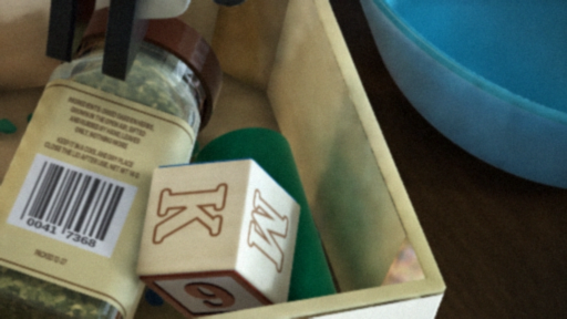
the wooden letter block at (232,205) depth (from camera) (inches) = 21.5
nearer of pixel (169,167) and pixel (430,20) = pixel (169,167)
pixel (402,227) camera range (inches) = 21.9
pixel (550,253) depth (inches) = 25.1
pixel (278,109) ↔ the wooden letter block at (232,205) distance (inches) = 4.0
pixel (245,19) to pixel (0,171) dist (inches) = 3.3
